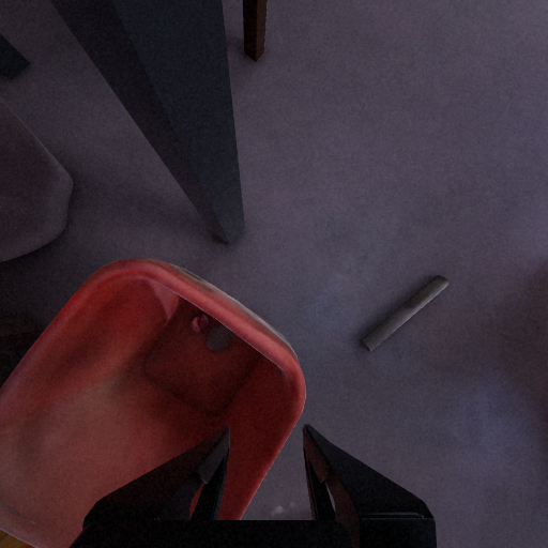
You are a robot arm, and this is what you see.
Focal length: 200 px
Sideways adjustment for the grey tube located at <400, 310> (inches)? Just about 9.3 inches to the right.
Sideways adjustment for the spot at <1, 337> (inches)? Just about 14.3 inches to the left.
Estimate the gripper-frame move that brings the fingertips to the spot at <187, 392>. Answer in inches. You'd move 5.1 inches to the left, 2.6 inches down and 7.4 inches forward.
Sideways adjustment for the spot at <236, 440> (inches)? Just about 1.5 inches to the left.
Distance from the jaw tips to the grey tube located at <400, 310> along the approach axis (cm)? Around 23.4 centimeters to go.
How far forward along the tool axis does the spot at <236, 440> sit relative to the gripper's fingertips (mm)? The spot at <236, 440>: 100 millimeters.
